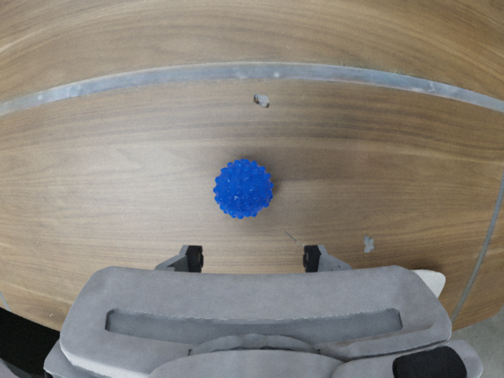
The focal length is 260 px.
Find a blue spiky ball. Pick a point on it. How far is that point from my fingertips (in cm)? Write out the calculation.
Where the fingertips would meet: pixel (253, 252), depth ≈ 19.6 cm
Blue spiky ball: pixel (245, 185), depth ≈ 24.1 cm
Ahead = object depth - fingertip depth = 24.1 - 19.6 = 4.5 cm
Right of the fingertips ≈ -0.7 cm
Down from the fingertips ≈ -5.3 cm
Total distance = √(ahead² + right² + down²) = √(4.5² + (-0.7)² + (-5.3)²) = 7.0 cm
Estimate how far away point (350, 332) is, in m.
0.099
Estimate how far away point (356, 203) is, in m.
0.303
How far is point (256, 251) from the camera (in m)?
0.324
